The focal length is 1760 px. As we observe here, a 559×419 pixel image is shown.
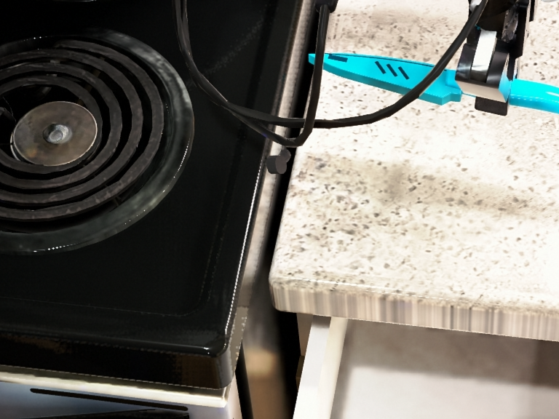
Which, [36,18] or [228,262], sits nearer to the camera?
[228,262]

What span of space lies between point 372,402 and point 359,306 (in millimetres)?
121

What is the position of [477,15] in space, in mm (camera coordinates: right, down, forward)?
(104, -102, 926)

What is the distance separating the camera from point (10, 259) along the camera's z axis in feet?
3.49

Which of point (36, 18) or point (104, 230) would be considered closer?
point (104, 230)

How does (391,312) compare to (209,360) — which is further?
(391,312)

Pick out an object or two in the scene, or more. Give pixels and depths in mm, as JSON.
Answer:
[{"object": "cyan knife", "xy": [543, 94], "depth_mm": 1095}]

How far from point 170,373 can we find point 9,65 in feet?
0.83

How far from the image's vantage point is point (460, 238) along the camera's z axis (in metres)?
1.11

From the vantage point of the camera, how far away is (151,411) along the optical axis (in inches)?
41.82

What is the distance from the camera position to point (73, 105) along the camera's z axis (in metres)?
1.12

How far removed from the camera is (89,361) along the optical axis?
103.4 cm

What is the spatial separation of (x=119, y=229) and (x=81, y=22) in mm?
179

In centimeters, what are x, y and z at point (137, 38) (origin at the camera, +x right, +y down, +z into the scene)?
(-9.4, -11.3, 116.7)

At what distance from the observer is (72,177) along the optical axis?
1.09 m

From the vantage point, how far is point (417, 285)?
109.5cm

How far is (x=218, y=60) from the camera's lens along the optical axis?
115.1 centimetres

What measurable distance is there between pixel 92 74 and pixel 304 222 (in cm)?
16.7
